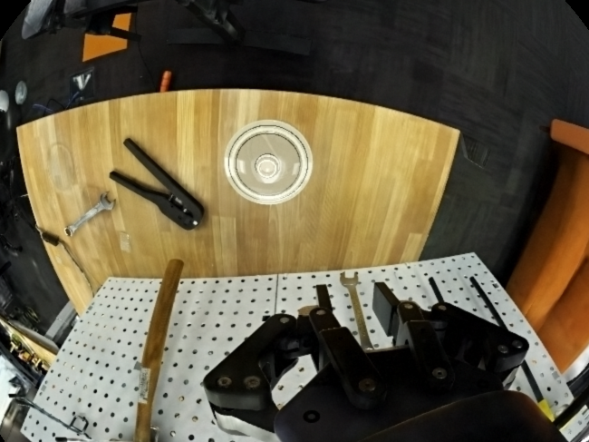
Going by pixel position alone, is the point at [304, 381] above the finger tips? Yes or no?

No.

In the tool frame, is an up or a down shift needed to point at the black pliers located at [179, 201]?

Up.

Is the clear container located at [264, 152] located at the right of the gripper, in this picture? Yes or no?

No.

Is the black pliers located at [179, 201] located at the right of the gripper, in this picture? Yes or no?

No.

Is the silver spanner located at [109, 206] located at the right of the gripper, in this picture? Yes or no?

No.

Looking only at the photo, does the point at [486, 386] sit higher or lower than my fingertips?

Lower.

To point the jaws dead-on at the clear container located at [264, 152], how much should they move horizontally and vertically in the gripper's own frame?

Left 0.071 m / up 0.107 m.

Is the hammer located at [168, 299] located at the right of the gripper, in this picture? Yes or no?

No.

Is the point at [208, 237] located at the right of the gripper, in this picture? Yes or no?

No.

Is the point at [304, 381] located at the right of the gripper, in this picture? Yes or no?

No.

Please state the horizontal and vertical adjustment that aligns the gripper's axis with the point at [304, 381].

Left 0.030 m / down 0.151 m.

